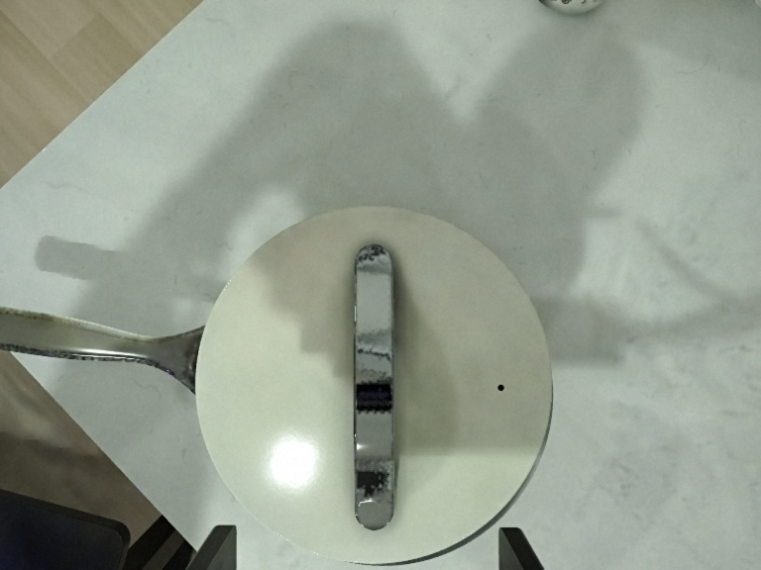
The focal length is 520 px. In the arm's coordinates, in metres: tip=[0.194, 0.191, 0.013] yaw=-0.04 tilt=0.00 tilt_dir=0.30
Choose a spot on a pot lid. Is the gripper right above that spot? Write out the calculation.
Pot lid: pixel (316, 323)
Where the gripper would land: (370, 457)
Gap right in the picture ≈ -0.032 m
Gap up in the picture ≈ 0.072 m
Picture right, in the arm's axes = (cos(yaw), sin(yaw)) = (cos(-0.04), sin(-0.04)) = (0.999, -0.040)
Picture up, in the arm's axes = (-sin(yaw), cos(yaw)) = (0.040, 0.999)
Move = gap right × picture right + gap up × picture up = -0.032 × (0.999, -0.040) + 0.072 × (0.040, 0.999) = (-0.029, 0.073) m
Goal = tip + move = (0.194, 0.191) + (-0.029, 0.073) = (0.165, 0.264) m
Length of the move = √((-0.029)² + 0.073²) = 0.079 m
Lined up (within 0.02 m)? 0.079 ≥ 0.02, so no
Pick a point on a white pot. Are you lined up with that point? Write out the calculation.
White pot: pixel (60, 335)
Where the gripper would land: (370, 457)
Gap right in the picture ≈ -0.181 m
Gap up in the picture ≈ 0.064 m
Picture right, in the arm's axes = (cos(yaw), sin(yaw)) = (cos(-0.04), sin(-0.04)) = (0.999, -0.040)
Picture up, in the arm's axes = (-sin(yaw), cos(yaw)) = (0.040, 0.999)
Move = gap right × picture right + gap up × picture up = -0.181 × (0.999, -0.040) + 0.064 × (0.040, 0.999) = (-0.178, 0.071) m
Goal = tip + move = (0.194, 0.191) + (-0.178, 0.071) = (0.016, 0.262) m
Length of the move = √((-0.178)² + 0.071²) = 0.192 m
Lined up (within 0.02 m)? 0.192 ≥ 0.02, so no
